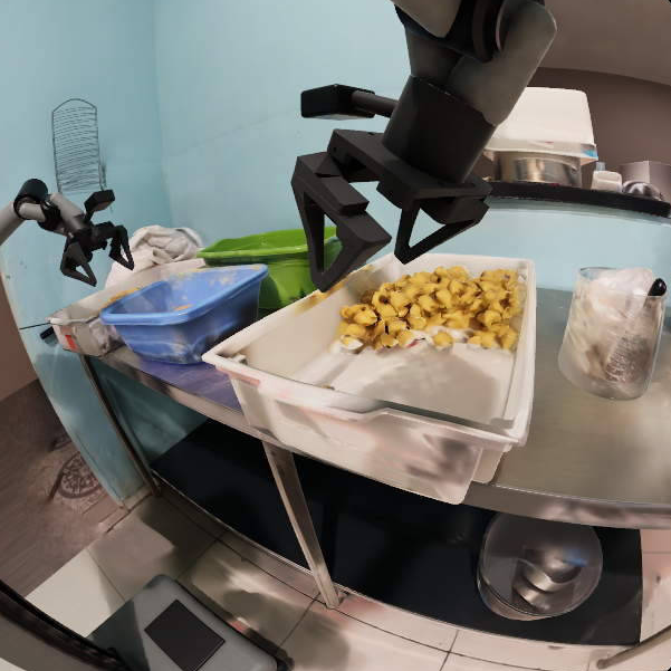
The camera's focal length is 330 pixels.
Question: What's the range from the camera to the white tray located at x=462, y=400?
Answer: 351 mm.

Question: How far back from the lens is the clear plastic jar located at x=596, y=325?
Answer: 292 mm.

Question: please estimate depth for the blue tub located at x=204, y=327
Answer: 472 mm.

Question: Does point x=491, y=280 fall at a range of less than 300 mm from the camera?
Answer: No.

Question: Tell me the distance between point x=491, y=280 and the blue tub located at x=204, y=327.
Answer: 470 mm.

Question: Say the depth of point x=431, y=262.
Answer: 632 mm.

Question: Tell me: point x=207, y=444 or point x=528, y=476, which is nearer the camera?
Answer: Point x=528, y=476.

